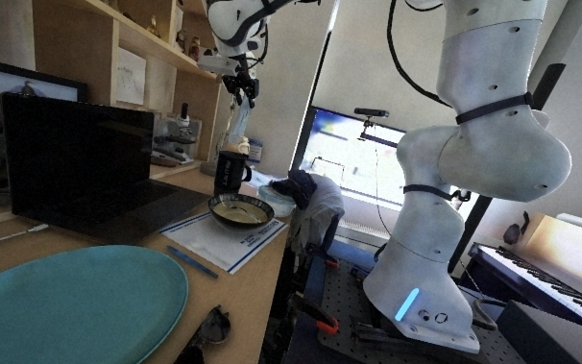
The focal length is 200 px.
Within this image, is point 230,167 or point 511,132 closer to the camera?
point 511,132

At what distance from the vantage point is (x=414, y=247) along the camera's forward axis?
376mm

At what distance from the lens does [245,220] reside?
2.128ft

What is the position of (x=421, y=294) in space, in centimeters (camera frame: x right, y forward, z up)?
(24.2, 36.8, -21.0)

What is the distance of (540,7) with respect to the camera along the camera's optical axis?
0.25 meters

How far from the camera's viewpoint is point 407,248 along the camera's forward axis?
1.260 ft

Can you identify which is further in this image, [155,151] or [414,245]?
[155,151]

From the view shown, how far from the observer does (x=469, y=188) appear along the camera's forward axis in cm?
33.4

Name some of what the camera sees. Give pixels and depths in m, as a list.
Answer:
- sunglasses (221, 331): 0.301 m
- bowl (259, 206): 0.699 m
- black laptop (103, 185): 0.594 m
- black mug (233, 175): 0.755 m
- microscope (162, 137): 0.985 m
- white mail envelope (229, 254): 0.485 m

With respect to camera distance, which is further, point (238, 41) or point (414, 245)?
point (238, 41)

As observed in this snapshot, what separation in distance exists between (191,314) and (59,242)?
315 mm

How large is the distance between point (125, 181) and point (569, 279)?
1878 mm

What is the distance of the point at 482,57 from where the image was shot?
28.0 cm

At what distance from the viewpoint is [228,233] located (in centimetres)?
56.9

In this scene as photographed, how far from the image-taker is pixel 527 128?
27.1 centimetres

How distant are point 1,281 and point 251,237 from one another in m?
0.42

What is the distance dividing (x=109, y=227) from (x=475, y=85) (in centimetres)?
73.6

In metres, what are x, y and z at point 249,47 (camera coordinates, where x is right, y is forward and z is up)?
(-0.123, 0.594, 0.392)
